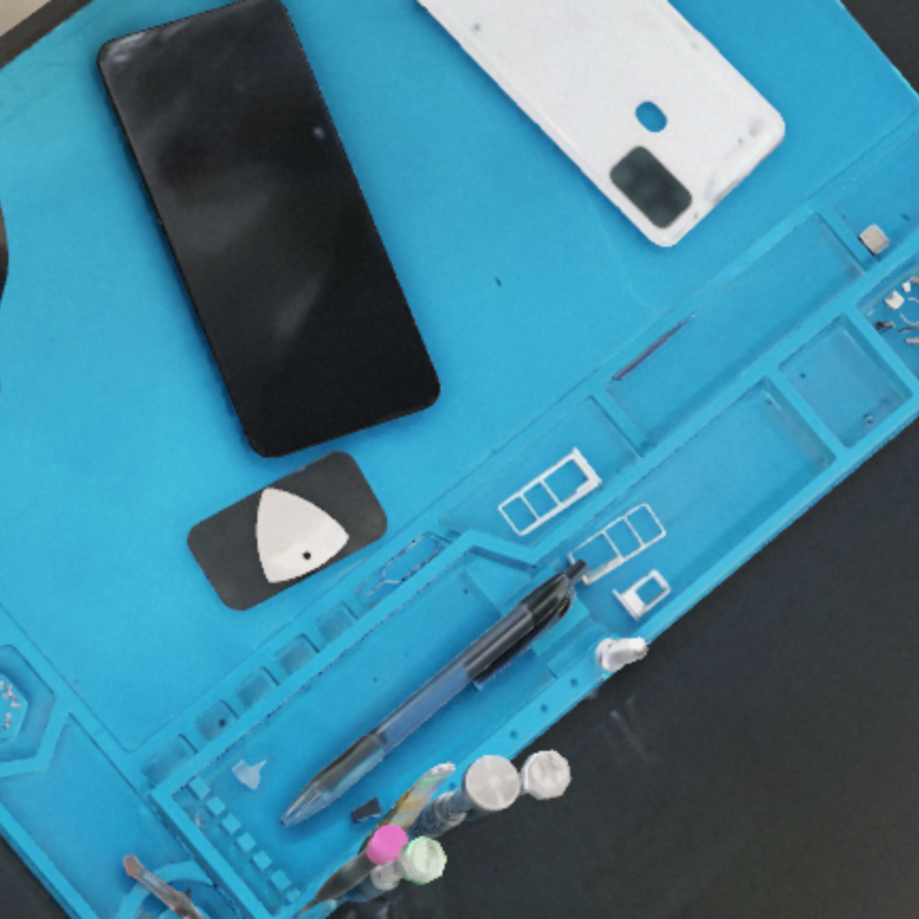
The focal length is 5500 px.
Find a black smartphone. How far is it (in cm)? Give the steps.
Pixel: (343, 343)
Edge pixels: (184, 17), (353, 433)
Apparent span = √((353 - 184)² + (433 - 17)²) = 449 px
True span ≈ 16.3 cm
Depth = focal length × true span / apparent span = 5500 × 16.3 / 449 = 199.7 cm
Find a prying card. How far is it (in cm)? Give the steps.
Pixel: (232, 577)
Edge pixels: (204, 576), (370, 487)
Apparent span = √((370 - 204)² + (576 - 487)²) = 188 px
True span ≈ 7.0 cm
Depth = focal length × true span / apparent span = 5500 × 7.0 / 188 = 204.8 cm
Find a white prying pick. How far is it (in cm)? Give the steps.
Pixel: (279, 518)
Edge pixels: (259, 508), (316, 565)
Apparent span = √((316 - 259)² + (565 - 508)²) = 81 px
True span ≈ 2.8 cm
Depth = focal length × true span / apparent span = 5500 × 2.8 / 81 = 190.1 cm
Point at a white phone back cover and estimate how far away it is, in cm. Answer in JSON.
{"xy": [598, 73], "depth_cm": 201.3}
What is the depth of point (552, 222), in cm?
199.4
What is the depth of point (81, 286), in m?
1.937
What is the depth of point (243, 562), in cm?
192.2
